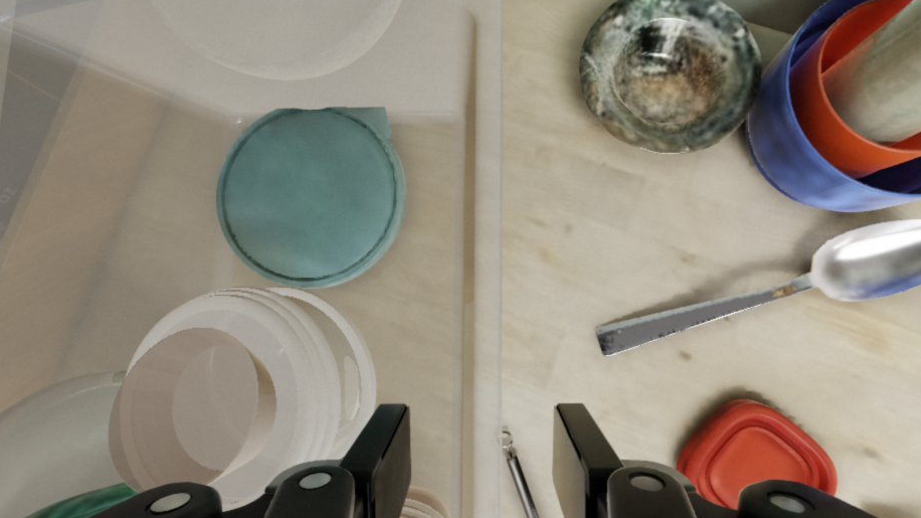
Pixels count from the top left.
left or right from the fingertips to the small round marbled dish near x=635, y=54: right
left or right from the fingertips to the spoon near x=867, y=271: right
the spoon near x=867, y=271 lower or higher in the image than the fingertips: higher
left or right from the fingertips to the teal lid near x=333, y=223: left
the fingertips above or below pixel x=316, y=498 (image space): above
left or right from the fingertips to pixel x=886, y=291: right
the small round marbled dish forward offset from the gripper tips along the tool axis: 0.15m
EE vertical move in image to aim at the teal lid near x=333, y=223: up
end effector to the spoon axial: 0.12m
